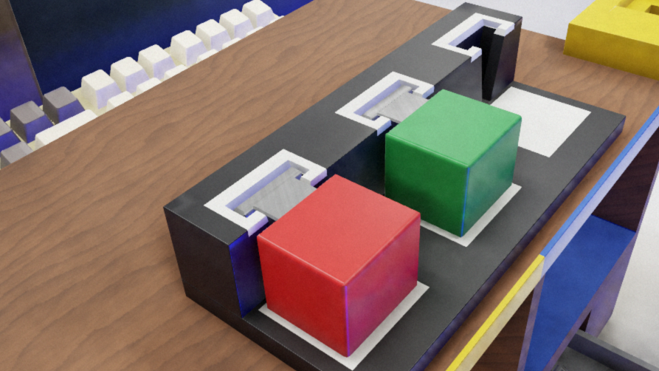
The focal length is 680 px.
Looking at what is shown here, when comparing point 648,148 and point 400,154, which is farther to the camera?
point 648,148

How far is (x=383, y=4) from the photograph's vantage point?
0.284m

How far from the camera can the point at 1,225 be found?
0.183 meters

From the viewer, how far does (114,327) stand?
0.154 m

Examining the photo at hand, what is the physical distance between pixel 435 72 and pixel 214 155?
0.070 metres

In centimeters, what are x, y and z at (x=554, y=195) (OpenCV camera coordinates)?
(5.7, 0.3, 17.4)

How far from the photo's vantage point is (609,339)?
29.6 cm

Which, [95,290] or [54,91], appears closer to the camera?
[95,290]

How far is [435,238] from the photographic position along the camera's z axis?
16.3 centimetres

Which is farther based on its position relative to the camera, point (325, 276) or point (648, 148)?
point (648, 148)

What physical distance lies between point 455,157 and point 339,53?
0.112 metres

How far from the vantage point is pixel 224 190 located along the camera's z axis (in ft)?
0.480

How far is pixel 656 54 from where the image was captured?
0.223 metres

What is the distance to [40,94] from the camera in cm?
38.7

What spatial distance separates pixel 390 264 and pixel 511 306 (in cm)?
4.0

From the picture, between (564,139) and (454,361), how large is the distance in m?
0.081

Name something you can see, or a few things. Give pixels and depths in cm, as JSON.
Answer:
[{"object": "green block", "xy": [457, 148], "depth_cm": 15.4}, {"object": "red block", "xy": [327, 277], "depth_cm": 12.5}]

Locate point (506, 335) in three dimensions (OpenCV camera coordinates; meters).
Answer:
(0.048, 0.041, 0.185)
